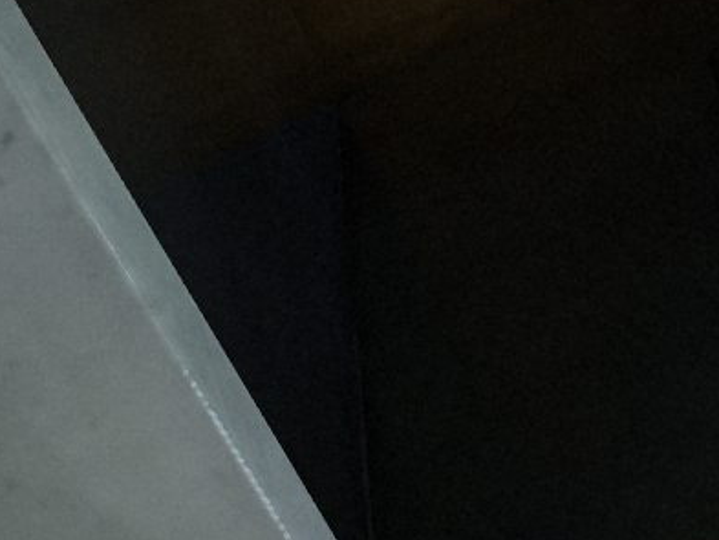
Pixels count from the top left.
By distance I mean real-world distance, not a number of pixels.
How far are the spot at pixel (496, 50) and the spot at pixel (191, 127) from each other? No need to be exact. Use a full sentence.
In the real scene, the spot at pixel (496, 50) and the spot at pixel (191, 127) are separated by 53 centimetres, point to point.
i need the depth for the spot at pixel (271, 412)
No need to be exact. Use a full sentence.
Measured from the camera, the spot at pixel (271, 412) is 46 centimetres away.
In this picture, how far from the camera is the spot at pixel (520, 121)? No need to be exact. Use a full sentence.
From where the picture was taken, the spot at pixel (520, 121) is about 86 centimetres away.
